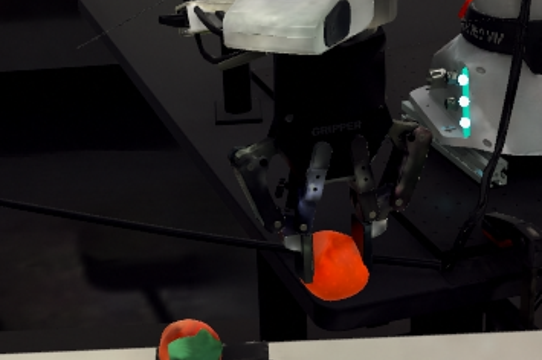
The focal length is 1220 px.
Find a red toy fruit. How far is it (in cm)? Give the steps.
Pixel: (336, 273)
Edges: (331, 300), (345, 235)
Size in the image = √((345 - 331)² + (300 - 235)²) = 66 px
Real size ≈ 4.7 cm
Depth = focal length · real size / size in the image = 1220 · 4.7 / 66 = 86.9 cm
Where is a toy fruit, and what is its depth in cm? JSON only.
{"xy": [187, 356], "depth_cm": 102.4}
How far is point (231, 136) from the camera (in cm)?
150.3
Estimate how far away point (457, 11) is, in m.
1.888
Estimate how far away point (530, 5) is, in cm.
116.5
